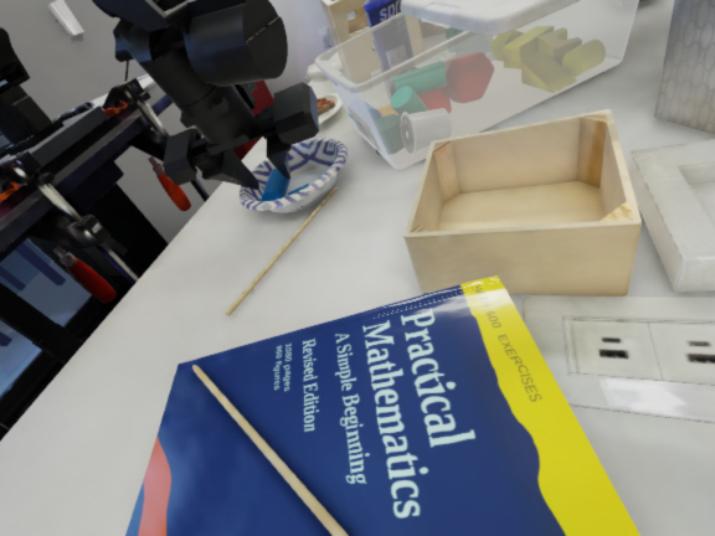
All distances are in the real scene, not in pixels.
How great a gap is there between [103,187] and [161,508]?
499 mm

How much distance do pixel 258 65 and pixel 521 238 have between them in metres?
0.23

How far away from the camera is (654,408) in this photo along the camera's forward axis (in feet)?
0.70

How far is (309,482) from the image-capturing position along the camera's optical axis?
19.2 centimetres

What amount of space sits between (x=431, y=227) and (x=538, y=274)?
96 mm

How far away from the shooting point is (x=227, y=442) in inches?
8.73

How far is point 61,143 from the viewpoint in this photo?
1.499 ft

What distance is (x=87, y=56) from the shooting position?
1.37 m

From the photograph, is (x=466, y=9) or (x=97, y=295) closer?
(x=466, y=9)

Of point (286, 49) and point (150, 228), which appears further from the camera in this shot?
point (150, 228)

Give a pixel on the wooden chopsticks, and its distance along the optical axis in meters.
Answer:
(260, 441), 0.209 meters

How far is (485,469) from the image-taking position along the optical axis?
0.17 metres

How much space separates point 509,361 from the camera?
207mm

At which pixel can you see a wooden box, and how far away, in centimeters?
[549, 235], 24.4 centimeters

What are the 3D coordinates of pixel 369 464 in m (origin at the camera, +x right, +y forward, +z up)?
(0.005, 0.190, -0.097)

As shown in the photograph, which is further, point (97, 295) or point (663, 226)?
point (97, 295)

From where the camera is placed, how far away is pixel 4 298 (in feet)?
3.32

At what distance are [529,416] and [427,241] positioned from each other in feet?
0.42

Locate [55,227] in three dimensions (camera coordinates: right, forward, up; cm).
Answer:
(-36.4, 41.8, 4.9)
